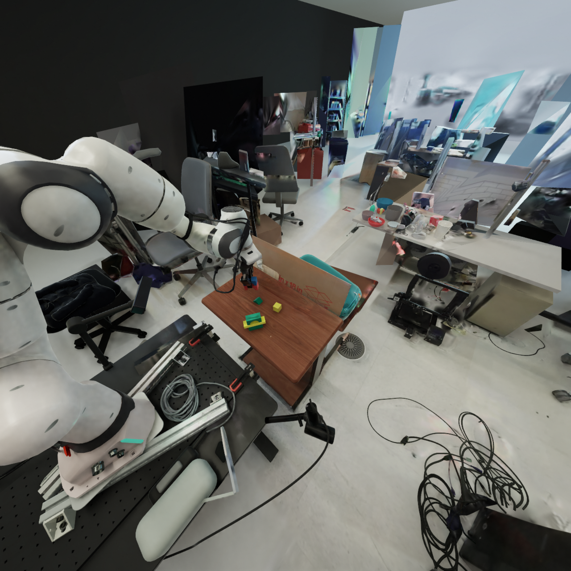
Would you say the rounded off-white case seen at (175, 508) sits under 20 cm away from the camera? Write 1 for yes and 0 for no. 0
How far is the grey chair seen at (163, 247) from where the picture was taken? In centimetres, please. Just the number. 160.9
Give me the range from the camera to pixel (211, 349). In centimetres, please. Just the number. 81.3
How far away does pixel (161, 403) sit from the point where this was shot? In centimetres, please. Just the number. 64.5
The grey chair seen at (163, 247) from the rounded off-white case seen at (175, 508), distance? In centimetres, please. Just the number. 160.0
Give me the range from the camera to pixel (476, 451). In centimetres, please. Just the number. 110.2
Which has the lower depth value, pixel (95, 300) or pixel (141, 565)? pixel (141, 565)
